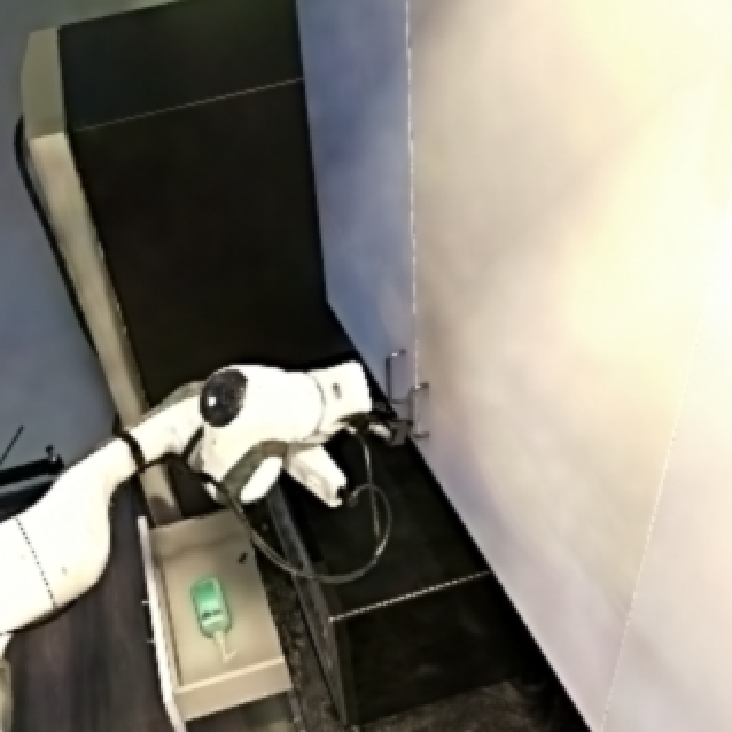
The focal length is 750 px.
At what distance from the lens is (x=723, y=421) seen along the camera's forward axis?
561mm

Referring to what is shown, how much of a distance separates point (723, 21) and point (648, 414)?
297 mm

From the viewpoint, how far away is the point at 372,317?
1316mm

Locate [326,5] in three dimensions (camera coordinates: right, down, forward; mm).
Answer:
(-63, -535, 1086)

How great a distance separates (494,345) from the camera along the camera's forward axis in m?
0.875

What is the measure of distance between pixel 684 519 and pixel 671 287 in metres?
0.188

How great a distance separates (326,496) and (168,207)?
27.30 inches

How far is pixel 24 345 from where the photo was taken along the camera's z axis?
243.8 centimetres

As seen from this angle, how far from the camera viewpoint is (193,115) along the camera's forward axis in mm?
1283

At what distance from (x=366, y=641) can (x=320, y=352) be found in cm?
67.9

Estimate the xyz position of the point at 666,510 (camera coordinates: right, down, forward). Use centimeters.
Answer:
(23.1, 11.2, 65.7)

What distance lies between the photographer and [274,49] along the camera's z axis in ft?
4.813

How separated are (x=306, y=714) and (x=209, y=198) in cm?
96.7

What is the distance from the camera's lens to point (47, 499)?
0.808m

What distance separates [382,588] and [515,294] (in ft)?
1.957

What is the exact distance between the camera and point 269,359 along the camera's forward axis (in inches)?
65.76

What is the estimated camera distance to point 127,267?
1408 mm

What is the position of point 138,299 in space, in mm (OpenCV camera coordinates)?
(-465, -137, 1460)
